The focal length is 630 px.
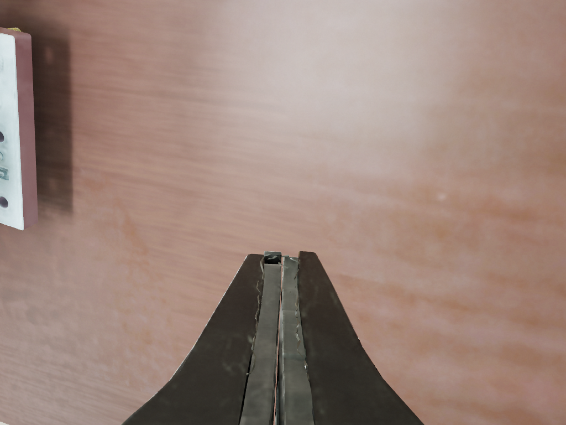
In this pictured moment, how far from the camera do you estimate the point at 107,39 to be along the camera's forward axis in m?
0.337

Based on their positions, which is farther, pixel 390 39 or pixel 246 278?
pixel 390 39

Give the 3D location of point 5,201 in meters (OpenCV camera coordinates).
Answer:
(-0.161, -0.007, 0.363)

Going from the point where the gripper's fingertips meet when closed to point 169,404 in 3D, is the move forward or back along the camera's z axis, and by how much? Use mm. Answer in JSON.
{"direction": "back", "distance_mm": 42}

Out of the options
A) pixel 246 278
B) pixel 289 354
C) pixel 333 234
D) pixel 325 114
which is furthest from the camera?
pixel 333 234

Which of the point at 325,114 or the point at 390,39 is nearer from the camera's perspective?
the point at 390,39

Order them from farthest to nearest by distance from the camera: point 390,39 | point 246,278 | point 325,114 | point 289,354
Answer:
point 325,114, point 390,39, point 246,278, point 289,354

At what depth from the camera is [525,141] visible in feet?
0.901

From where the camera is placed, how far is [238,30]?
0.307 meters

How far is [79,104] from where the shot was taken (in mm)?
359

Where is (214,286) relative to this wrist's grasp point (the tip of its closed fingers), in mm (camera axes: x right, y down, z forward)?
(-40, 32, 267)

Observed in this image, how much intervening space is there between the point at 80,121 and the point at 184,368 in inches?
12.76

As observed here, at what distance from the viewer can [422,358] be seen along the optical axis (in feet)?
1.086

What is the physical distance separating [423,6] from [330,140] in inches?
2.96

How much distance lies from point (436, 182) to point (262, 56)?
104mm

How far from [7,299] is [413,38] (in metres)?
0.329

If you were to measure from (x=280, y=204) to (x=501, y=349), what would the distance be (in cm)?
13.3

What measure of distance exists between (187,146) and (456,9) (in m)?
0.154

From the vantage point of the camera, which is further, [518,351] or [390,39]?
[518,351]

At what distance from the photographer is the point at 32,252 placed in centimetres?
41.4

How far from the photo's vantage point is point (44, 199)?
0.394 metres

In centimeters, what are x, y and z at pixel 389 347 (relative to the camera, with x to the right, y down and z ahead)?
(5.7, 7.2, 33.6)

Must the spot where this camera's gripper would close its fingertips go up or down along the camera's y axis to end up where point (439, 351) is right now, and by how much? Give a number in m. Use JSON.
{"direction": "down", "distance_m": 0.061}

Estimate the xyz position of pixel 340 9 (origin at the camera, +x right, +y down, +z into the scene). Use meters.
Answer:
(0.026, -0.092, 0.285)

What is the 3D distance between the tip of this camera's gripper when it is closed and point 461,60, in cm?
20.5

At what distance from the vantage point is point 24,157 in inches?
13.57

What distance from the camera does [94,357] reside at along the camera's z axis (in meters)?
0.426
